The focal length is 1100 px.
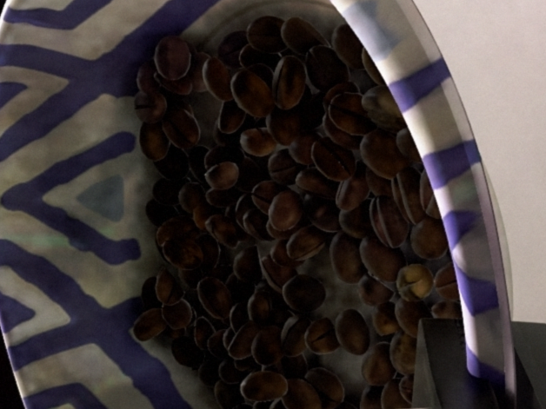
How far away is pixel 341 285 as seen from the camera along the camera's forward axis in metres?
0.214

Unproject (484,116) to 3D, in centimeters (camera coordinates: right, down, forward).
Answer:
(4.6, -1.9, 24.3)

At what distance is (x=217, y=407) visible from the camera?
247 mm

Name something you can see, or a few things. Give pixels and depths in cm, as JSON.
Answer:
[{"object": "coffee bean", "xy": [301, 34], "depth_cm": 20.0}]

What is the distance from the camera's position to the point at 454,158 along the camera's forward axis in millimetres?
144

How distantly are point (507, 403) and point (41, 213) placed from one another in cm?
13.4

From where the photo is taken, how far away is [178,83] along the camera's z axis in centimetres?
22.3

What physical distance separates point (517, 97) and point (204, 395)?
0.095 metres

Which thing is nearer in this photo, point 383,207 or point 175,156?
point 383,207

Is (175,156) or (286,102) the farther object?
(175,156)

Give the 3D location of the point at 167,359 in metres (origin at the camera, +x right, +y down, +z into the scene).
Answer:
(-0.024, 0.036, 0.252)

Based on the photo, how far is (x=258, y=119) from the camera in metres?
0.215

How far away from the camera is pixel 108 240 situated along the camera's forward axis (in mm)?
252

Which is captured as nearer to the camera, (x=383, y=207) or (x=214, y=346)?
(x=383, y=207)

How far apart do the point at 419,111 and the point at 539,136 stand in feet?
0.303

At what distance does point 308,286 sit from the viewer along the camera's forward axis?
8.31 inches

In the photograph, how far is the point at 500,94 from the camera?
0.782 ft

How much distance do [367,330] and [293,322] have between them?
0.66 inches
